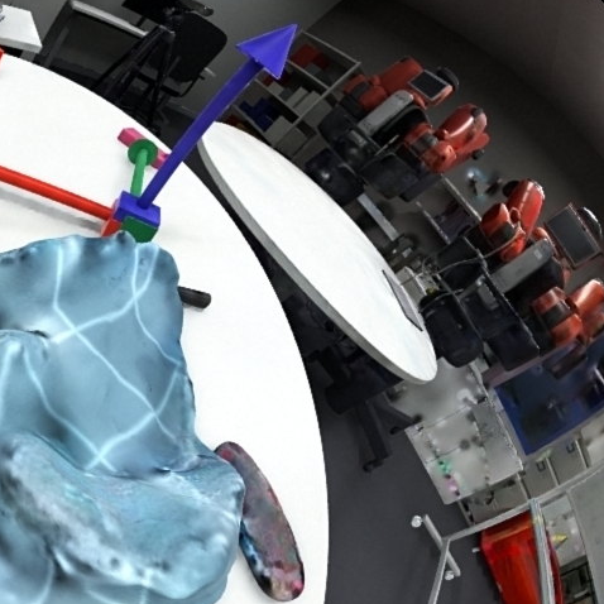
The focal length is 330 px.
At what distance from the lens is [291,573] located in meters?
0.200

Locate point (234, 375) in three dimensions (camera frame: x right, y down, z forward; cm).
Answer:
(-6.9, 7.5, 32.5)

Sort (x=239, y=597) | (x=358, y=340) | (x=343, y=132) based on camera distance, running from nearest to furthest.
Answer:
(x=239, y=597) < (x=358, y=340) < (x=343, y=132)

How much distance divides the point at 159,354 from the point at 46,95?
1.818ft

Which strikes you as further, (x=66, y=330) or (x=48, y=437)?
(x=66, y=330)

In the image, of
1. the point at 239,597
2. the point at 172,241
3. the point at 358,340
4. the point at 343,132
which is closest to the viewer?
the point at 239,597

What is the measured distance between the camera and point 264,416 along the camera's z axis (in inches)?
12.59

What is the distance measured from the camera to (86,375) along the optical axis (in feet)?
0.551

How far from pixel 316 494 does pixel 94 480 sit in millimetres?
240

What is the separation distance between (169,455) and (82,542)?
9.9cm

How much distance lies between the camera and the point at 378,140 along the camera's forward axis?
5.503ft

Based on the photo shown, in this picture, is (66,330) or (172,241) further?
(172,241)

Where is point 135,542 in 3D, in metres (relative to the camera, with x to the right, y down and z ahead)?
(-0.072, 0.106, 0.104)

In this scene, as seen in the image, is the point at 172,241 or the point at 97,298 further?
the point at 172,241

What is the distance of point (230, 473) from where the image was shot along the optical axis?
0.181 meters

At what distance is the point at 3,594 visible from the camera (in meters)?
0.057

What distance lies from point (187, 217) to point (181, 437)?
34.4 centimetres

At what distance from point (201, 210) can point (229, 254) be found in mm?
101

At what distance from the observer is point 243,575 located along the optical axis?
18.3cm

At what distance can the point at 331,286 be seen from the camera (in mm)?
730

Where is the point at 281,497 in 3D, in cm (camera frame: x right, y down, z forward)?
(-1.5, 17.8, 26.4)

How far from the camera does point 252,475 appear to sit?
242 millimetres

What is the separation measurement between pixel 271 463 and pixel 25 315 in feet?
0.802
